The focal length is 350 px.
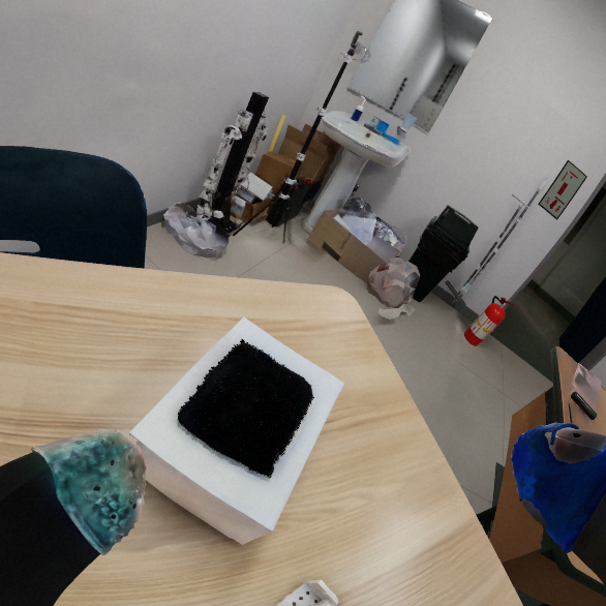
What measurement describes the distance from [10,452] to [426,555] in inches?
15.60

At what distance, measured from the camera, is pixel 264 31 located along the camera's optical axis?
4.047ft

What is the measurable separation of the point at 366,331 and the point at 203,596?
0.405 meters

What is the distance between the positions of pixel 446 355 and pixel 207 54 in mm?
1935

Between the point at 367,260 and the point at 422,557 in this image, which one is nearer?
the point at 422,557

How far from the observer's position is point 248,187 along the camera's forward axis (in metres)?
1.861

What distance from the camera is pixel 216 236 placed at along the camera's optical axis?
1.610m

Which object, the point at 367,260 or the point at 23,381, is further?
the point at 367,260

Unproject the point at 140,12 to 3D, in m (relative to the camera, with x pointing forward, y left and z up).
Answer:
(0.717, 0.525, 0.883)

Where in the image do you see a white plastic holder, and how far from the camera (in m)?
[304, 604], 0.210 m

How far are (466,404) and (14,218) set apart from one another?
6.209ft

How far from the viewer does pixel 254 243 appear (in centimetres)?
185.0

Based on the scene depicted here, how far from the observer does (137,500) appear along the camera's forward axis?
0.221 feet

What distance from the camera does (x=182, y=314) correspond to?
386mm

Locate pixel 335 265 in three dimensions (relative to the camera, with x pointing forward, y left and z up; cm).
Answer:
(204.4, -19.4, 22.4)

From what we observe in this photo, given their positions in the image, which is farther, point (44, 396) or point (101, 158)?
point (101, 158)

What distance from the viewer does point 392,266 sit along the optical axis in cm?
187.2

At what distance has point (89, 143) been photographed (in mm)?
946
